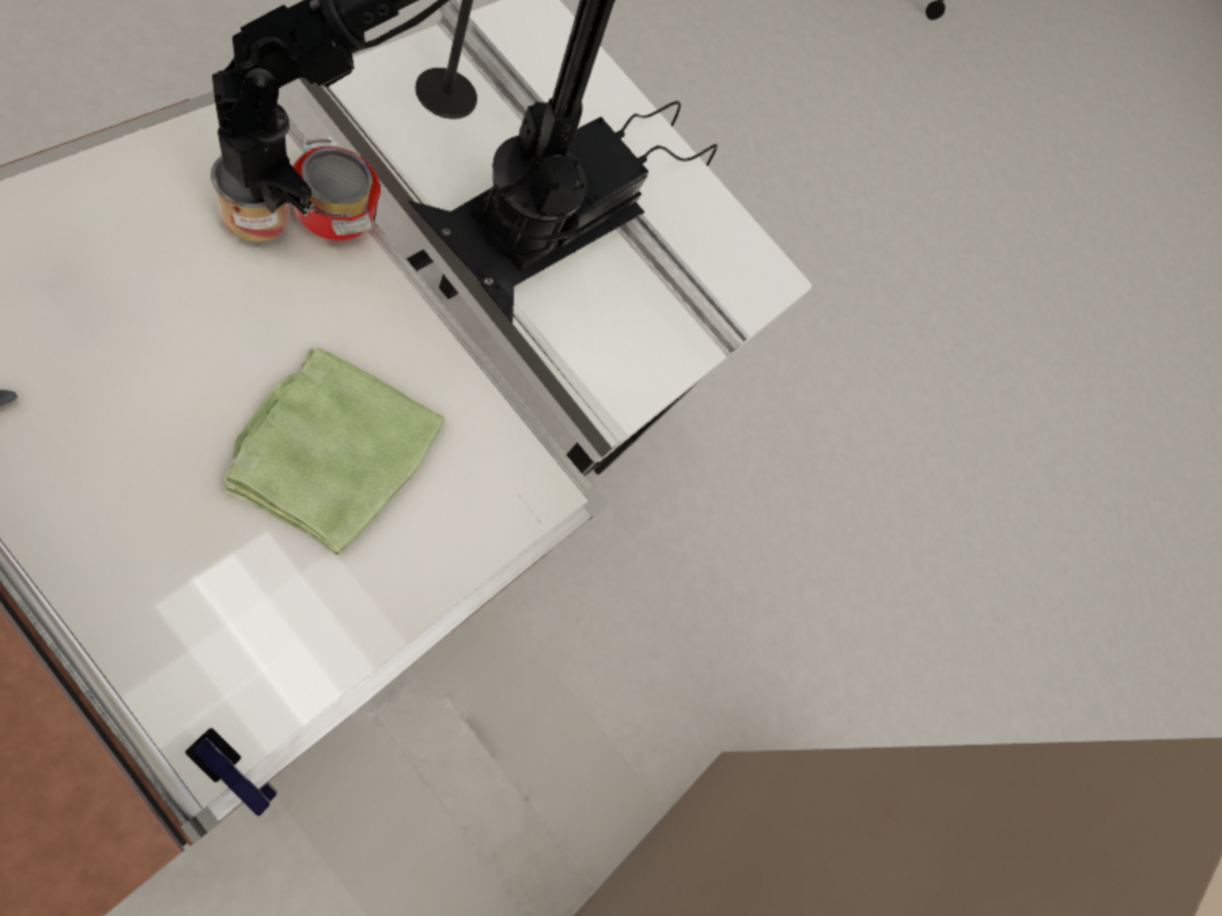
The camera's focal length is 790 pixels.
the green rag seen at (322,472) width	0.150 m.
